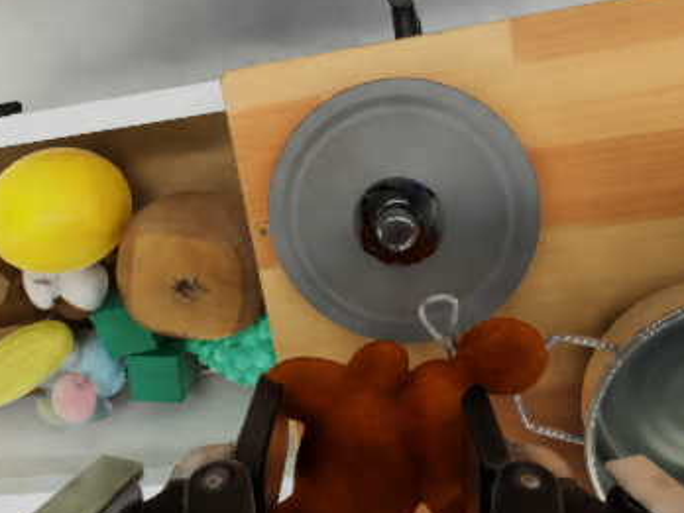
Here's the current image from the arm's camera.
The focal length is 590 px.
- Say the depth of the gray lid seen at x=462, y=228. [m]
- 0.202 meters or so.
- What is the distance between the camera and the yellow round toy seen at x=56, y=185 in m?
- About 0.277 meters.
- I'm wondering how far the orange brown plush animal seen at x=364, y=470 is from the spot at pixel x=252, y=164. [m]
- approx 0.117 meters
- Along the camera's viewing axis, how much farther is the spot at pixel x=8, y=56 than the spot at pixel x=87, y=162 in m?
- Depth difference is 0.528 meters.
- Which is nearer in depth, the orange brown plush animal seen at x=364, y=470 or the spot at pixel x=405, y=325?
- That's the orange brown plush animal seen at x=364, y=470.
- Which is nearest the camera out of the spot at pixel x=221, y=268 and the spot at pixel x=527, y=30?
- Going with the spot at pixel x=527, y=30.
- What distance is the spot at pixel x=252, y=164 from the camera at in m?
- Looks like 0.218 meters.
